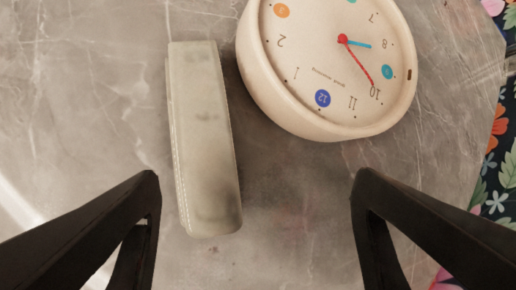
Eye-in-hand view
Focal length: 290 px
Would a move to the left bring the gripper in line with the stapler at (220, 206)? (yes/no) yes
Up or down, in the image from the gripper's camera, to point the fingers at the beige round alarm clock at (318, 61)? up
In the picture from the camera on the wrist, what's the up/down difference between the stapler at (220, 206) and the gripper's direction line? 30 mm down
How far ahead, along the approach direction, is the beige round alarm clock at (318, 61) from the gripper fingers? 94 mm
